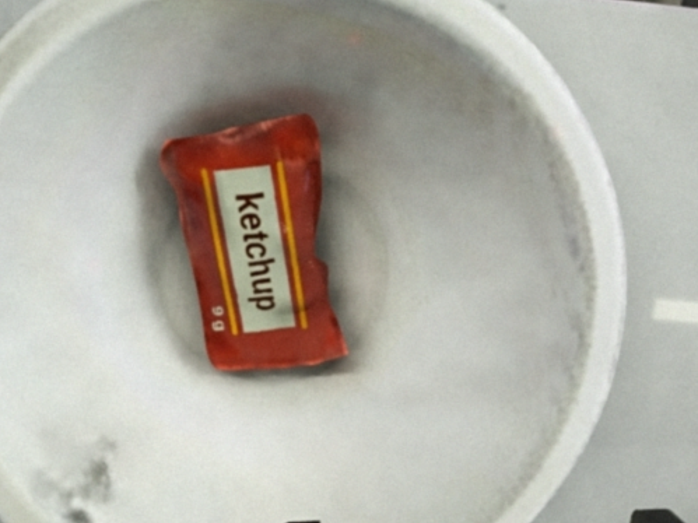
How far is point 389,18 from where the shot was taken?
0.643ft

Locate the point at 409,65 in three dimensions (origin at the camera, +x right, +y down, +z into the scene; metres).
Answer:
(0.013, -0.043, 0.209)

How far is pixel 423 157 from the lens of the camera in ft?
0.775

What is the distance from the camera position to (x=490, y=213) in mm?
227

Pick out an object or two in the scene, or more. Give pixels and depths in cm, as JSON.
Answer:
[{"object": "small red packet", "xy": [288, 322], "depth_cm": 25.3}]

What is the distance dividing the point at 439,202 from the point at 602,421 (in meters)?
0.090

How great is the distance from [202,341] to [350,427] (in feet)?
0.161

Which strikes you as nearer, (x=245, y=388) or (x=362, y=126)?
(x=362, y=126)

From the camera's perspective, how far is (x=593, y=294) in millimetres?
202

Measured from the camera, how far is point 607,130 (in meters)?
0.265

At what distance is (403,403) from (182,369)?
0.063 m

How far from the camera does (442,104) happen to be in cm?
21.5

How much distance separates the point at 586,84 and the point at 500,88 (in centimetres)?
7.6

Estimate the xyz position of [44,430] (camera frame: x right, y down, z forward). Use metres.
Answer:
(-0.072, 0.040, 0.215)

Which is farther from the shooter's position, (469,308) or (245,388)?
(245,388)

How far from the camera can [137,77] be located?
21.3 cm

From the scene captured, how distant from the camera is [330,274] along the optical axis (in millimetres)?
261
